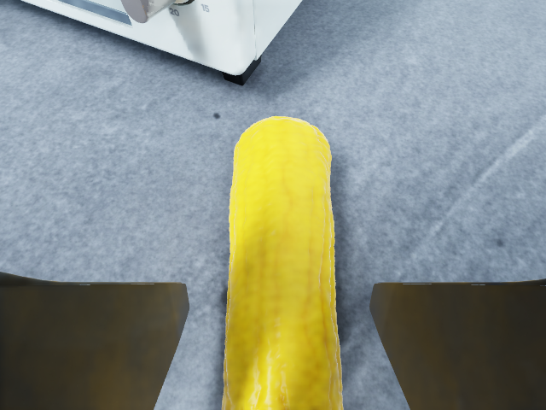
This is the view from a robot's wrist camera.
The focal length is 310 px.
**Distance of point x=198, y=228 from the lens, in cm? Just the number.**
14.5

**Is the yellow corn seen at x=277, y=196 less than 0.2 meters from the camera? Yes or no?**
yes

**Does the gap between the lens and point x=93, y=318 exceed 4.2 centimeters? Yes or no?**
yes

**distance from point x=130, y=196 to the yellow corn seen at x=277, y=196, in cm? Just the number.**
8.5

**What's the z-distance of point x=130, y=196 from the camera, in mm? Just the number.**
153

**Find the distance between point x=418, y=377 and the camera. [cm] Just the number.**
7.6

